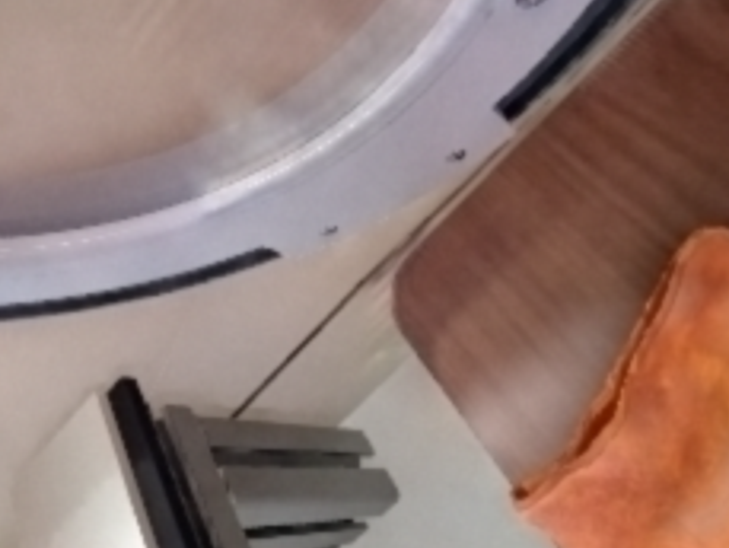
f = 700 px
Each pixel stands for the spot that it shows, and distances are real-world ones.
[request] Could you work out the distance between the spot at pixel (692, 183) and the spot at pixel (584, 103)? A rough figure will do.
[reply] 2 inches
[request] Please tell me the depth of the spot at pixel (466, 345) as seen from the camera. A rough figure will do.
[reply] 11 inches
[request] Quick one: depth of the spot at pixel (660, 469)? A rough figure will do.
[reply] 8 inches
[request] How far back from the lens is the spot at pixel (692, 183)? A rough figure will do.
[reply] 9 inches
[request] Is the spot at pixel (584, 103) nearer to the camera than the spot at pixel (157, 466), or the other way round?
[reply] The spot at pixel (157, 466)
